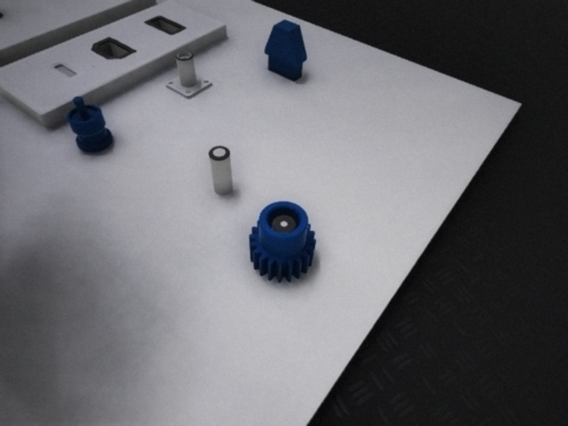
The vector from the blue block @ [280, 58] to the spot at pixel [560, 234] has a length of 15.0 cm.
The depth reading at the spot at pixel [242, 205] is 15.2 cm.
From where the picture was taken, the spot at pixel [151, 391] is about 10.8 cm away.
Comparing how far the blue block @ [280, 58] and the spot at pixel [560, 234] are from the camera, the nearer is the spot at pixel [560, 234].
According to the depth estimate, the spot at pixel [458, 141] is 18.2 cm from the camera.
